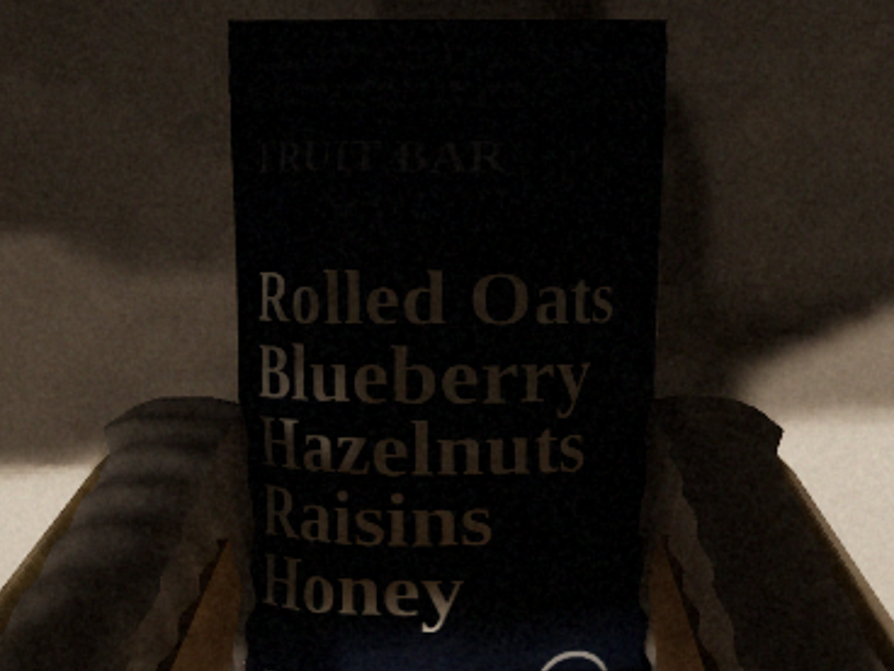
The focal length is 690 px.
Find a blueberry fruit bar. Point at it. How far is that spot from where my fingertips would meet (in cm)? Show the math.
Where the fingertips would meet: at (449, 454), depth ≈ 10.4 cm
Blueberry fruit bar: at (368, 205), depth ≈ 9.1 cm
Forward = object depth − fingertip depth = 9.1 − 10.4 = -1.3 cm
Right of the fingertips ≈ -1.0 cm
Down from the fingertips ≈ -3.7 cm
Total distance = √(forward² + right² + down²) = √((-1.3)² + (-1.0)² + (-3.7)²) = 4.0 cm
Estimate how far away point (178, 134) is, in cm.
21.0
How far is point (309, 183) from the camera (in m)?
0.092
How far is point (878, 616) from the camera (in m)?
0.064
